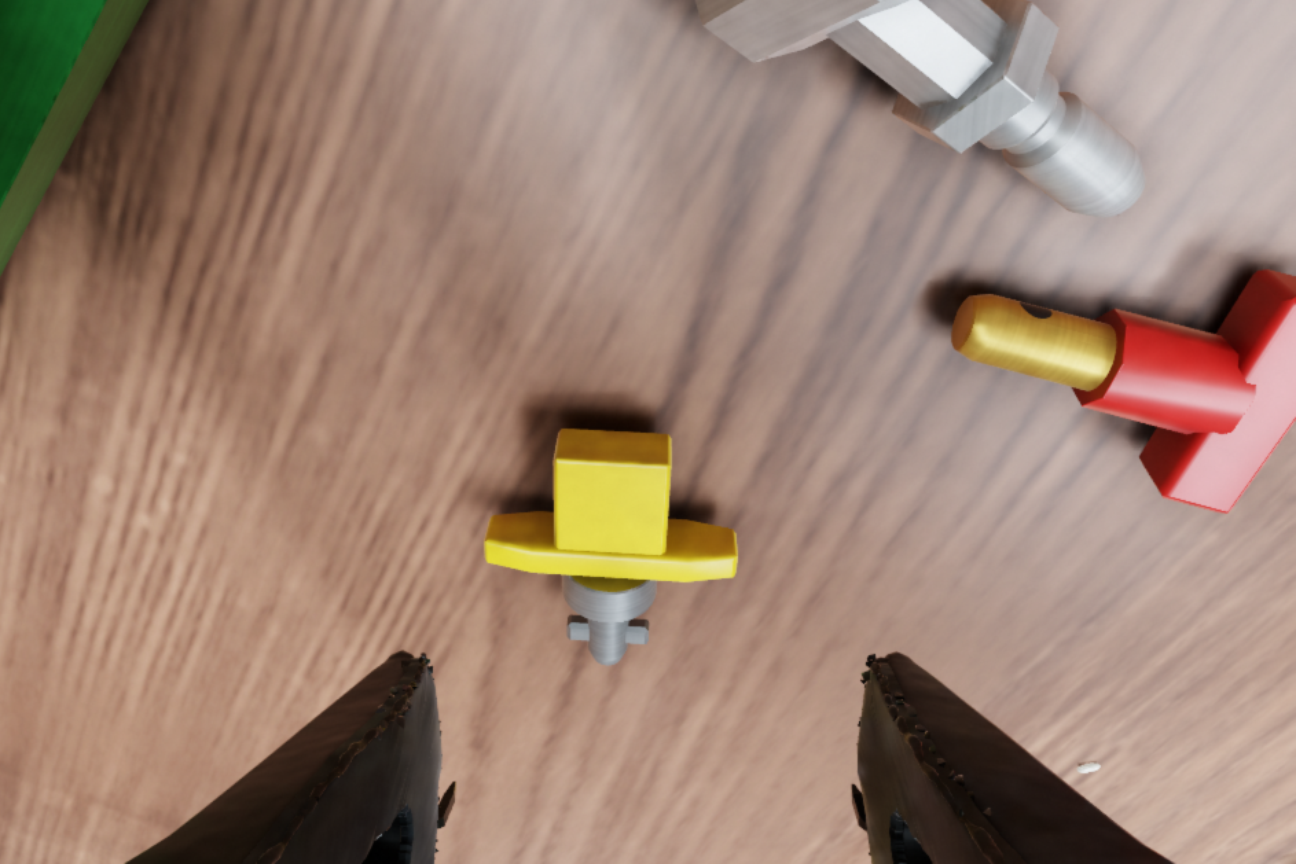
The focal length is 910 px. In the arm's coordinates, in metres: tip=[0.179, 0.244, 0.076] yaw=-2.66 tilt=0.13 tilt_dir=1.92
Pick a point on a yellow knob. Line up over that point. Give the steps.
Yellow knob: at (617, 539)
Where the gripper would land: (655, 353)
Offset right in the picture ≈ -0.008 m
Offset up in the picture ≈ -0.030 m
Picture right, in the arm's axes = (cos(yaw), sin(yaw)) = (cos(-2.66), sin(-2.66)) = (-0.886, -0.463)
Picture up, in the arm's axes = (-sin(yaw), cos(yaw)) = (0.463, -0.886)
Move = offset right × picture right + offset up × picture up = -0.008 × (-0.886, -0.463) + (-0.030) × (0.463, -0.886) = (-0.007, 0.030) m
New position = tip + move = (0.179, 0.244) + (-0.007, 0.030) = (0.172, 0.274) m
Distance to move = √((-0.007)² + 0.030²) = 0.031 m
Lined up before the move (within 0.02 m)? 0.031 ≥ 0.02, so no
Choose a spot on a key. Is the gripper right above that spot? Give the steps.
Key: at (1226, 416)
Where the gripper would land: (655, 353)
Offset right in the picture ≈ 0.085 m
Offset up in the picture ≈ -0.003 m
Picture right, in the arm's axes = (cos(yaw), sin(yaw)) = (cos(-2.66), sin(-2.66)) = (-0.886, -0.463)
Picture up, in the arm's axes = (-sin(yaw), cos(yaw)) = (0.463, -0.886)
Move = offset right × picture right + offset up × picture up = 0.085 × (-0.886, -0.463) + (-0.003) × (0.463, -0.886) = (-0.077, -0.037) m
New position = tip + move = (0.179, 0.244) + (-0.077, -0.037) = (0.102, 0.207) m
Distance to move = √((-0.077)² + (-0.037)²) = 0.085 m
Lined up (within 0.02 m)? 0.085 ≥ 0.02, so no
